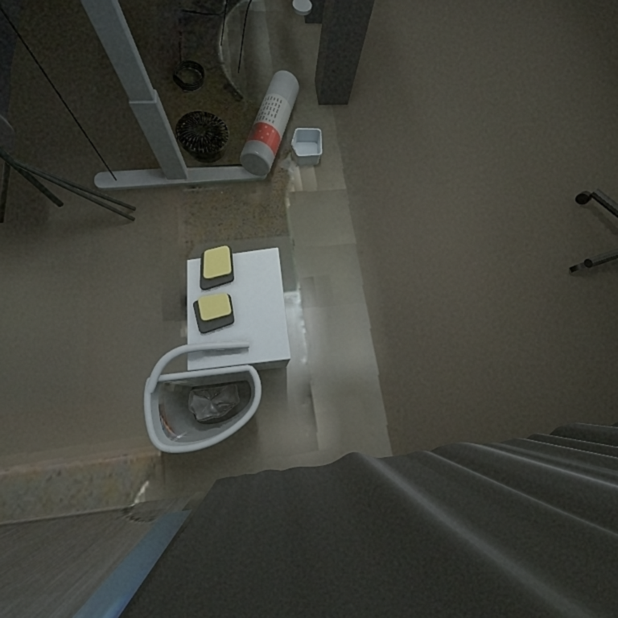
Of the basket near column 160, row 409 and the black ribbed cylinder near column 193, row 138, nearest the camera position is the basket.
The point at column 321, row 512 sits 0.66 m from the camera.
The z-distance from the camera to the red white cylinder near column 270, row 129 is 1.25 m.
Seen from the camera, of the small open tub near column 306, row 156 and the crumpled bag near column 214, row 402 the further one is the small open tub.
